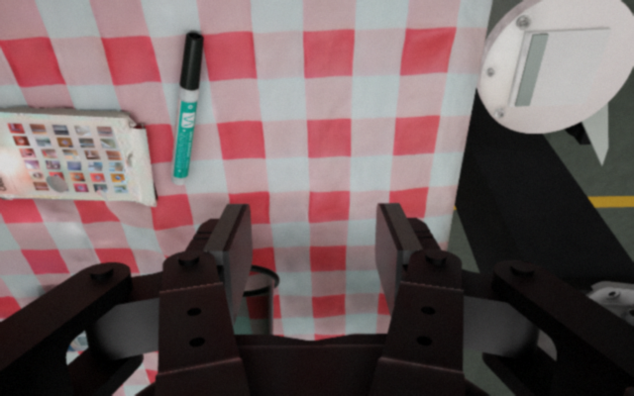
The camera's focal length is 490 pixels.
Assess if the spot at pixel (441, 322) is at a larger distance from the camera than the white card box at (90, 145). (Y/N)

N

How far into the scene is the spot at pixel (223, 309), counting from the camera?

approx. 3.4 inches

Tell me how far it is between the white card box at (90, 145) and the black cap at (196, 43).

approx. 5.7 inches

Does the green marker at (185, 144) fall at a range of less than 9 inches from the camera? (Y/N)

N

